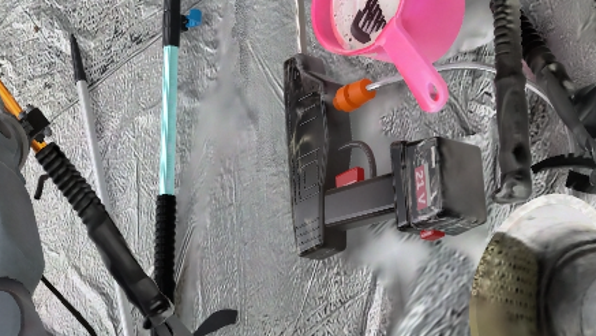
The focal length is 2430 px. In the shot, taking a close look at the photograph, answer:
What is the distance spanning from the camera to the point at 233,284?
285.5 cm

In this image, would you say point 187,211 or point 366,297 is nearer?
point 366,297

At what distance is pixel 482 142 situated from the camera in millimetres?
2597

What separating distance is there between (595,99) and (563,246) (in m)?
0.212

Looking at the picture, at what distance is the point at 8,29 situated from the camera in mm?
3308

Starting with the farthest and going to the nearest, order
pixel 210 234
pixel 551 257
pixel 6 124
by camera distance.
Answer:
1. pixel 210 234
2. pixel 6 124
3. pixel 551 257

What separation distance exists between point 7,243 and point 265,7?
0.709 metres

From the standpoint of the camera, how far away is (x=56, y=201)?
3.149m

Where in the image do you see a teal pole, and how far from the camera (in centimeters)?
[167,175], 294.8 centimeters

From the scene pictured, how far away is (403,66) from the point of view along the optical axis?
254.1 centimetres

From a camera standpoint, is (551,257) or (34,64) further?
(34,64)

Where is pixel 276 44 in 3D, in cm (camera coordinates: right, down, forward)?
(-2.6, -14.6, 288.2)

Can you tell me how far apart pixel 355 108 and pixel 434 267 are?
218mm

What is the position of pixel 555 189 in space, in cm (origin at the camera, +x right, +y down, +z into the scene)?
(26.5, 2.2, 250.5)

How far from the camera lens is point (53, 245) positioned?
10.285ft

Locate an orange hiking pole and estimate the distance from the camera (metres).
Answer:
[85,200], 2.756 metres

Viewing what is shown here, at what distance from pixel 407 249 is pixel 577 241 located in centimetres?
39.6

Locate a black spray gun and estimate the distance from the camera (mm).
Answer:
(333,187), 2715 mm

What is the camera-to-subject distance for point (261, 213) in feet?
9.327

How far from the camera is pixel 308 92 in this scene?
275.5cm

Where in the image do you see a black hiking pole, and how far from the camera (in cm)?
(506, 114), 247.9 cm
